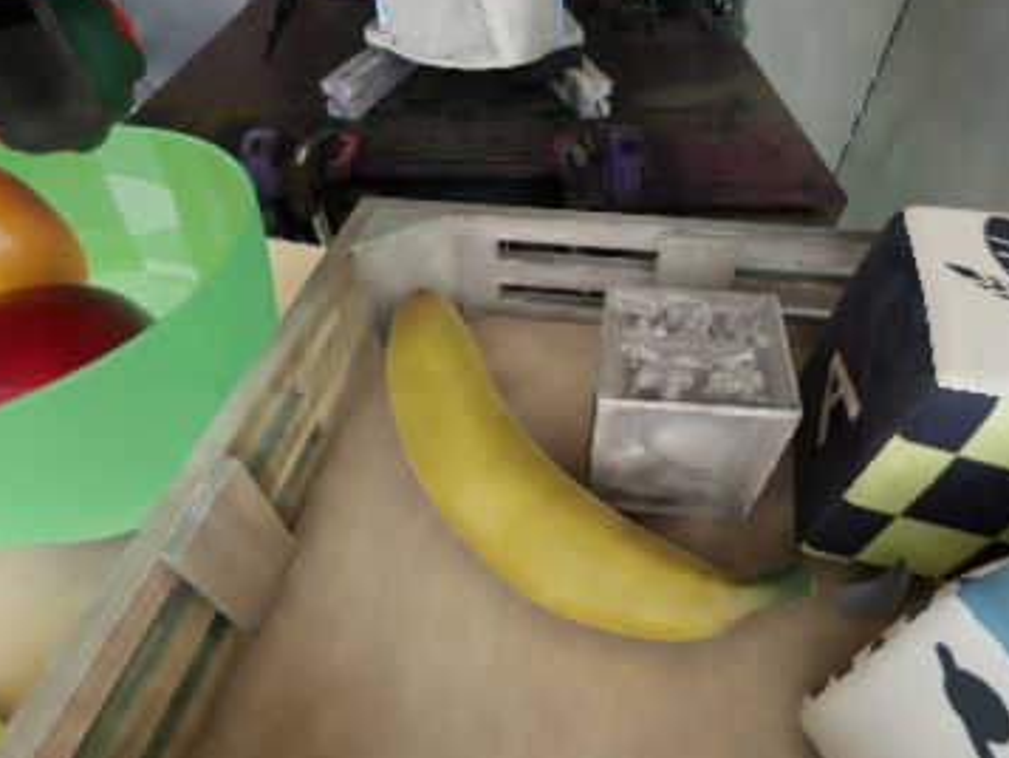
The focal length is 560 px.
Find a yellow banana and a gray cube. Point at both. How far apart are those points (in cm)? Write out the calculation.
Yellow banana: at (515, 496), depth ≈ 15.7 cm
Gray cube: at (659, 377), depth ≈ 15.9 cm
Gap in the image plane ≈ 5.3 cm
Depth gap = 15.9 − 15.7 = 0.2 cm
Distance = √(gap in the image plane² + depth gap²) = √(5.3² + 0.2²) = 5.3 cm
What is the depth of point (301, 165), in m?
0.360
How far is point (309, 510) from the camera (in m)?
0.195
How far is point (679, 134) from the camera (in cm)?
47.6
